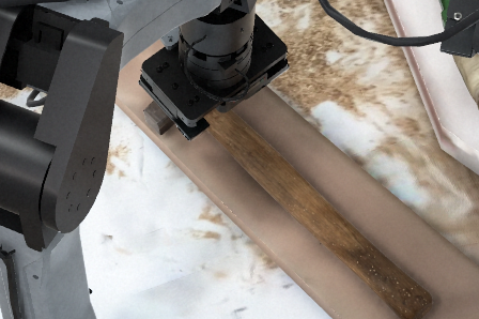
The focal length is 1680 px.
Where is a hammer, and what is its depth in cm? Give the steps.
Position in the image: (381, 279)
Edges: (303, 227), (328, 201)
Apparent size = √((328 − 303)² + (227 − 201)²) = 36 px
True size ≈ 2.9 cm
Depth = focal length × true size / apparent size = 1680 × 2.9 / 36 = 135.3 cm
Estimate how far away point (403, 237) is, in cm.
137.2
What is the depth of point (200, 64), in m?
1.284
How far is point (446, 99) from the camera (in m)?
1.414
